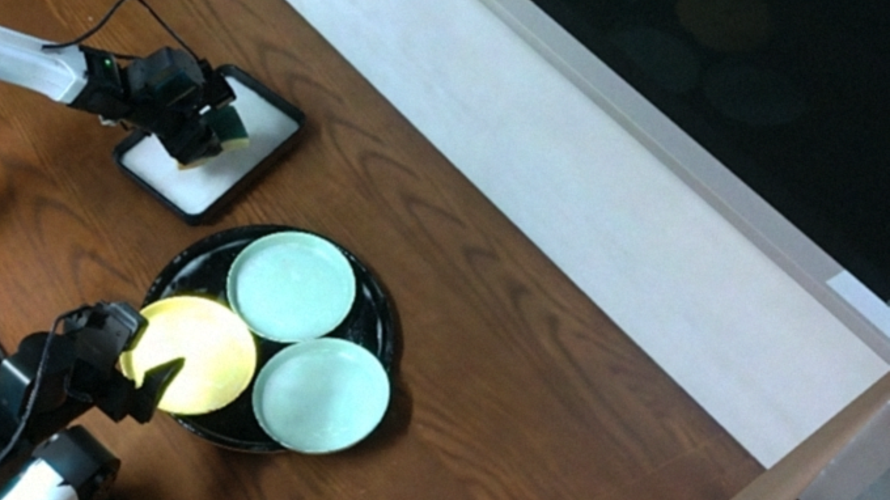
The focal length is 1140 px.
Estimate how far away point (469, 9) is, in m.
1.609
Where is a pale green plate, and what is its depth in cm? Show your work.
Position in the image: (347, 384)
Edge pixels: (252, 395), (388, 395)
Span in pixels = 388 - 252 = 136 px
Physical span: about 18.5 cm
Depth = focal length * physical span / span in pixels = 1140 * 18.5 / 136 = 155.1 cm
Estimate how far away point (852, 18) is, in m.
1.155
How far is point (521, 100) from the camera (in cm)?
161.4
